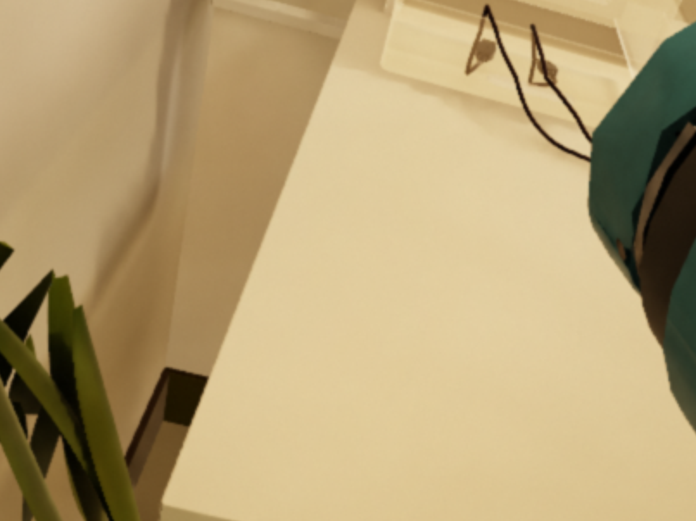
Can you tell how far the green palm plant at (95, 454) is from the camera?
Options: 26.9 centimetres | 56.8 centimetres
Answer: 26.9 centimetres
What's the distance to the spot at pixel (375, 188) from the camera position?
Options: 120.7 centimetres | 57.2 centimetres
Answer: 57.2 centimetres
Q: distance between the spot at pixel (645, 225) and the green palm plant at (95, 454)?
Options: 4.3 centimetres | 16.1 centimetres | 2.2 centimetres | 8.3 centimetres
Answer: 16.1 centimetres
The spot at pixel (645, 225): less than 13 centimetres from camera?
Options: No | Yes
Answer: No
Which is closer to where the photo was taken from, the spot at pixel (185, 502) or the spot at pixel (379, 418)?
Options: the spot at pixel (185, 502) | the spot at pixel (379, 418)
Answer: the spot at pixel (185, 502)
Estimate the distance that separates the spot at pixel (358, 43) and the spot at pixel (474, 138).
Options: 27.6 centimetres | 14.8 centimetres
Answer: 14.8 centimetres
